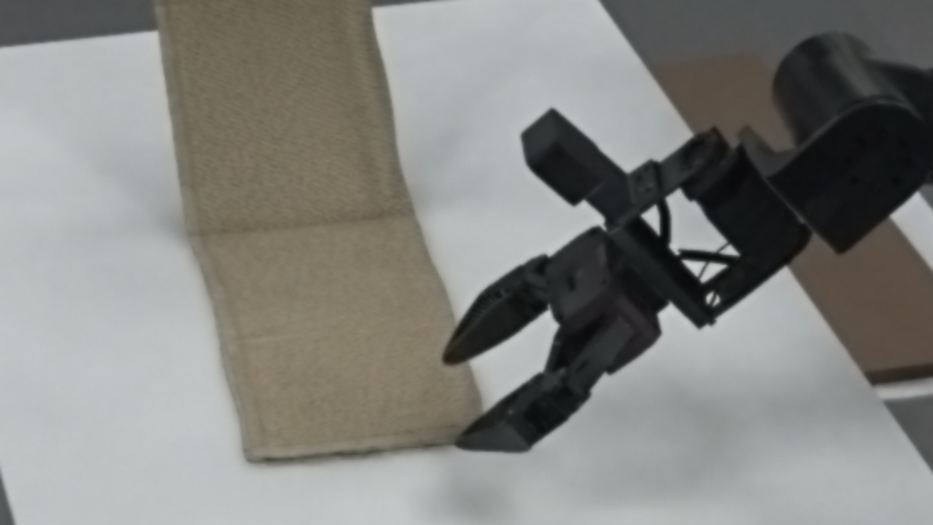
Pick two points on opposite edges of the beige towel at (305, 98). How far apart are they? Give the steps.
True span ≈ 16.8 cm
Edge pixels: (171, 129), (388, 80)
Span in the image = sqrt((388 - 171)^2 + (129 - 80)^2) = 222 px
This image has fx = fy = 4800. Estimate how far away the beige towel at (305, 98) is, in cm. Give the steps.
Distance from the camera = focal length * true span / span in the image = 4800 * 16.8 / 222 = 363.2 cm
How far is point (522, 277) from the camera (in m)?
3.157
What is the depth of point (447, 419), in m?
3.230
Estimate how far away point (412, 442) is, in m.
3.202
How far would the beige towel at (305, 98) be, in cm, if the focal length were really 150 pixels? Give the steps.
Distance from the camera = focal length * true span / span in the image = 150 * 16.8 / 222 = 11.4 cm
